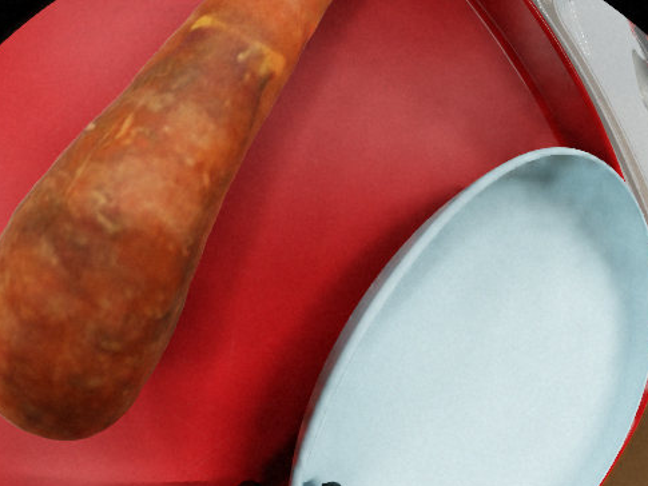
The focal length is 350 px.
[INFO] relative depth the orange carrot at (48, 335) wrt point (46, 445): -2.7 cm.
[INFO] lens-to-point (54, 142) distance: 6.2 cm.
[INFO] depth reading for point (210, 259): 7.5 cm.
